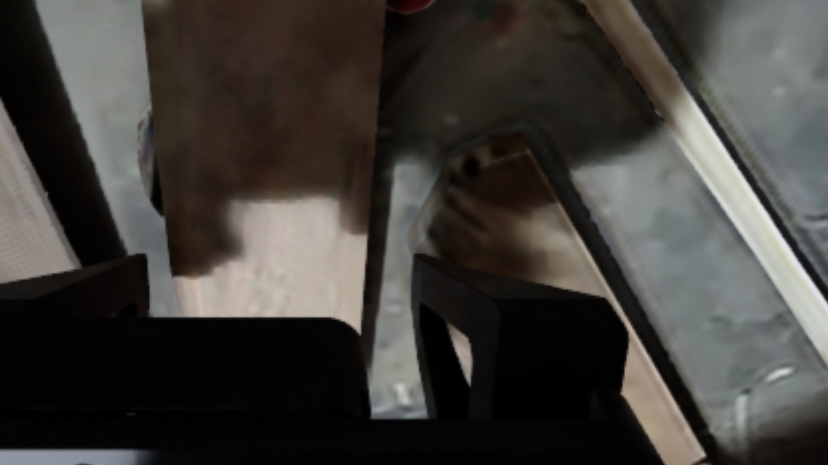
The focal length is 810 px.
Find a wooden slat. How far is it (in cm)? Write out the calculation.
Pixel: (284, 110)
Edge pixels: (145, 59), (380, 77)
Size in the image = sqrt((380 - 145)^2 + (77 - 59)^2) = 236 px
True size: about 4.9 cm
Depth = focal length * true size / size in the image = 810 * 4.9 / 236 = 16.8 cm
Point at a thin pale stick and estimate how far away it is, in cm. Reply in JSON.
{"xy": [709, 154], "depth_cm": 21.5}
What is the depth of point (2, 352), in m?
0.12
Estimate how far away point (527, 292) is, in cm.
13.4
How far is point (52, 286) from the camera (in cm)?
14.1
